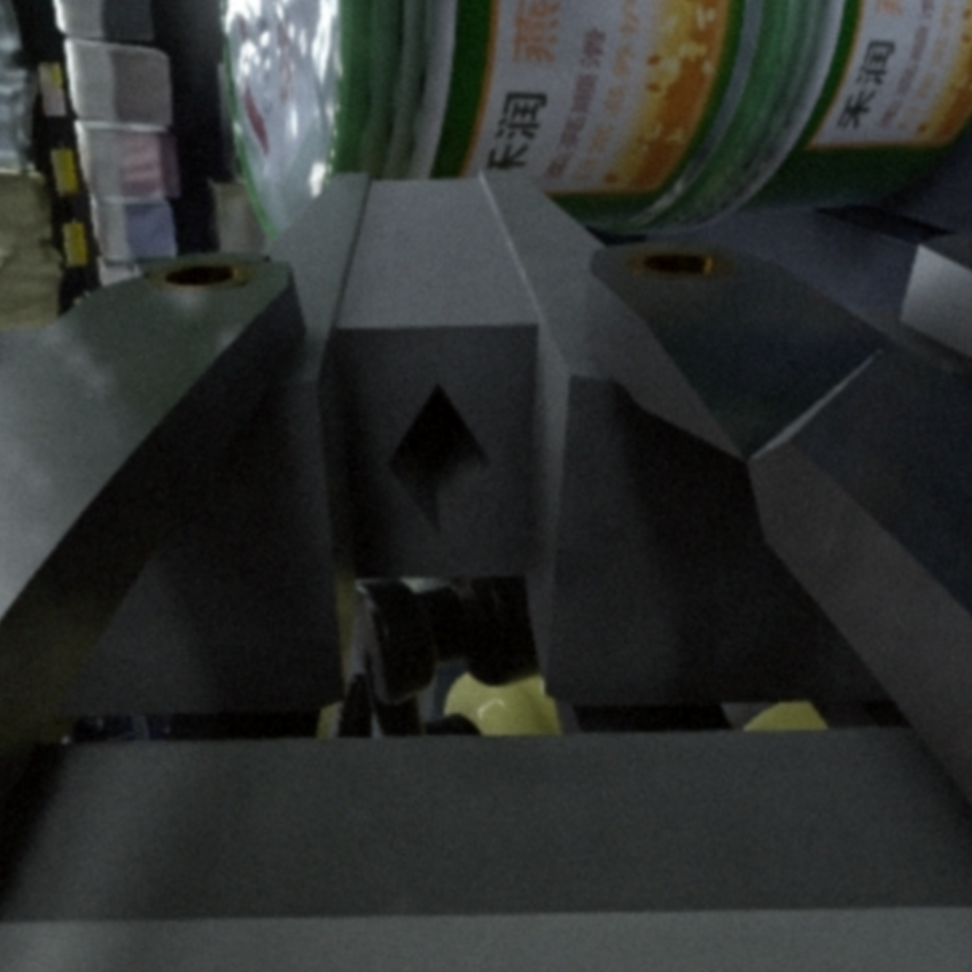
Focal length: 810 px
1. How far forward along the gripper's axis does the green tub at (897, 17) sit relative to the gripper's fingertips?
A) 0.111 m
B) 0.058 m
A)
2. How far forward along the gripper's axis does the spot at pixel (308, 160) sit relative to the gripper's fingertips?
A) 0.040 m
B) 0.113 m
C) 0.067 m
C)
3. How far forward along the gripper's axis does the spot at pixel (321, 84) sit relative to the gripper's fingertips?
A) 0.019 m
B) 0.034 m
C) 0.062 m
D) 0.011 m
C)
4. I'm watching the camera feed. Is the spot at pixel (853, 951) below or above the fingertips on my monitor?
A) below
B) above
A)
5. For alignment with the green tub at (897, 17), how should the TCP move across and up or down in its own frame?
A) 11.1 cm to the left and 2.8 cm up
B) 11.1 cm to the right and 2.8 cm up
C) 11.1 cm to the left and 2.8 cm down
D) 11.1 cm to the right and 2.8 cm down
B)
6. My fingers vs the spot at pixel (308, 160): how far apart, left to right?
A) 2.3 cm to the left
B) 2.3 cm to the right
A)
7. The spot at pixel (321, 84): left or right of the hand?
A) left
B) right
A)
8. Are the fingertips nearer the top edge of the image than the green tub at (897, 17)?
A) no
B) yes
A)
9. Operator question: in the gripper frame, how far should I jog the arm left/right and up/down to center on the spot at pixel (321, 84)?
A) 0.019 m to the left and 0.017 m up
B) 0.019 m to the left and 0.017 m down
A)
